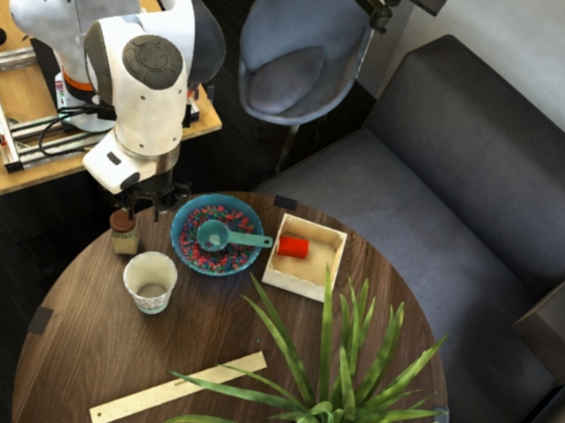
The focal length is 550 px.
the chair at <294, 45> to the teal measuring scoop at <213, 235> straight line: 54.6 in.
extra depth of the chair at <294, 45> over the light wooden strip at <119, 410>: 52.0 in.
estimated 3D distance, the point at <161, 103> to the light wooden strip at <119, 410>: 21.8 in.
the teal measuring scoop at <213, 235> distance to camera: 42.0 in.
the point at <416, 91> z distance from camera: 76.6 in.
